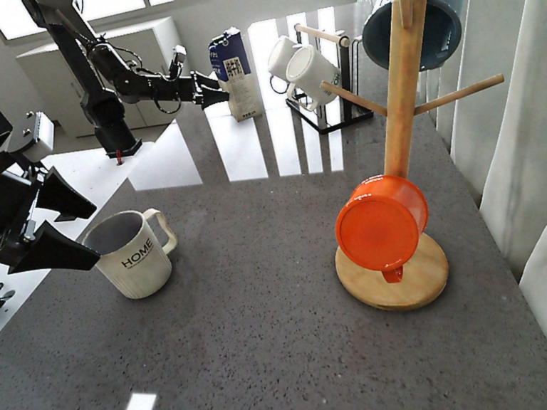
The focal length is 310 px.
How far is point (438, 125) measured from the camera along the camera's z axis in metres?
0.586

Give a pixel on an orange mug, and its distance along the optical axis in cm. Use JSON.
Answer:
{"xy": [389, 212], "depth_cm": 23.6}

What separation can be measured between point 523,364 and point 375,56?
1.025 feet

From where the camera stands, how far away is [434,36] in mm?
270

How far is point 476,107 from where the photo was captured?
43.3 centimetres

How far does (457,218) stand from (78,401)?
20.25 inches

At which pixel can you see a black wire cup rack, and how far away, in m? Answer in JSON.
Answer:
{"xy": [345, 45], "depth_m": 0.563}

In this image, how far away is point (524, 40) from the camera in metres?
0.256

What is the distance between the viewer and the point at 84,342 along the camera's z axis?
1.285ft

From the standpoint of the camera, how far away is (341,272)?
0.380 meters

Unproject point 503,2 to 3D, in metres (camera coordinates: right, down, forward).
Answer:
(0.263, -0.232, 0.351)

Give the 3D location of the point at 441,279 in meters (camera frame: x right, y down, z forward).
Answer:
(0.190, 0.084, 0.346)

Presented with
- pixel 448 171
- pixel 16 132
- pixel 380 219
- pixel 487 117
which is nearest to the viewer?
pixel 380 219

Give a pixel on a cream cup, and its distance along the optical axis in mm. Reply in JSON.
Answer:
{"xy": [125, 235], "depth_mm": 443}

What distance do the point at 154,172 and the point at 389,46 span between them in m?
0.559

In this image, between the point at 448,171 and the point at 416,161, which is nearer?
the point at 448,171

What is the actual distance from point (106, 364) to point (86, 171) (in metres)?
0.744

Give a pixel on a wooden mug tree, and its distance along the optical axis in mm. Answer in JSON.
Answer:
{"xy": [407, 49], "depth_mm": 217}

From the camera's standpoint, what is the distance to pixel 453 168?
1.655 feet

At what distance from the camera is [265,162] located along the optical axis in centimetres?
63.1

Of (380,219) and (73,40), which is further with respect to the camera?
(73,40)
